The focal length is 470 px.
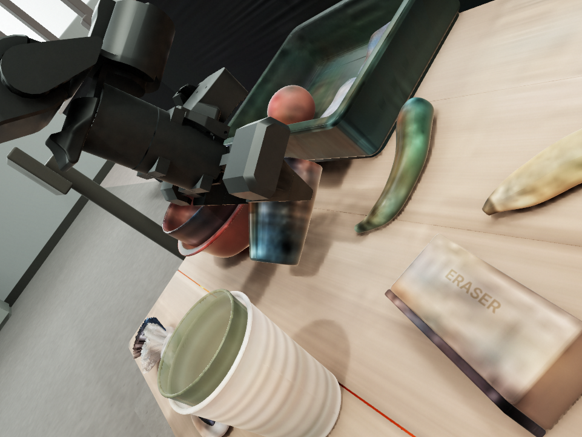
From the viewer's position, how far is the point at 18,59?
12.16 inches

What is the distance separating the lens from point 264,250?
17.58 inches

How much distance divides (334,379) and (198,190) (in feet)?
0.626

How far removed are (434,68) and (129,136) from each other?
0.358m

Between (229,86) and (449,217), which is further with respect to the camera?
(229,86)

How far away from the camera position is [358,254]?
0.450 metres

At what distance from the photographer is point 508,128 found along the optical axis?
400 mm

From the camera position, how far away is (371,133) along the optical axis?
507mm

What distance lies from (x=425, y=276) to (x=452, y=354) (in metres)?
0.062

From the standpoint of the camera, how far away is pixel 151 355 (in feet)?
1.926

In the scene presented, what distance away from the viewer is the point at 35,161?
0.990 m

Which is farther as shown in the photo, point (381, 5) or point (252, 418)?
point (381, 5)

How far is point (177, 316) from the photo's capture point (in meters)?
0.670

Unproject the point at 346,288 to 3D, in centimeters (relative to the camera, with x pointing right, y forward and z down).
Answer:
(5.0, 43.4, 6.3)

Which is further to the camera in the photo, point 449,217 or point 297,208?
point 297,208

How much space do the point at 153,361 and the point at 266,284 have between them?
181 mm

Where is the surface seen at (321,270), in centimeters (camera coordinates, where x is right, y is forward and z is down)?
(3.0, 47.9, 5.1)

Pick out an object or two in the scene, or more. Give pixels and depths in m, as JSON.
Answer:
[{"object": "white brush", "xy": [157, 334], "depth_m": 0.607}, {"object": "white cup", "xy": [289, 399], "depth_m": 0.324}, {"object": "curved green vegetable", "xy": [418, 112], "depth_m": 0.463}, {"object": "block eraser", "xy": [548, 366], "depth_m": 0.234}]
